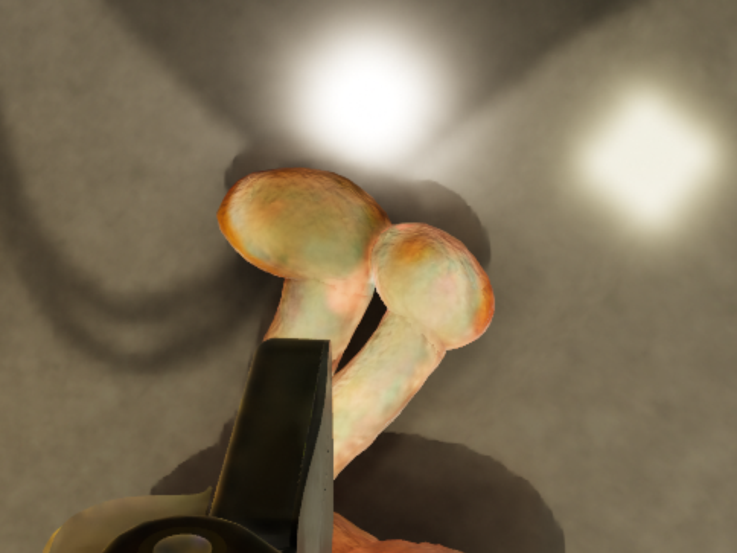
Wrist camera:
Input: what's the real distance the spot at pixel (174, 517) to the pink plush animal seen at (320, 238)
Output: 0.215m
Input: what's the real distance the spot at pixel (136, 284) to the spot at pixel (693, 486)
Output: 0.133m
Input: what's the real distance the spot at pixel (128, 462) to the spot at pixel (293, 227)
Output: 0.079m
Input: what's the real distance the spot at pixel (561, 494) to the spot at pixel (22, 238)
Output: 0.132m
Input: Quick one: the pink plush animal seen at (320, 238) or the spot at pixel (174, 517), which is farther out from the camera?
Output: the pink plush animal seen at (320, 238)
Input: Does the gap between the lens and the spot at pixel (136, 284) exceed 0.61m?
Output: no
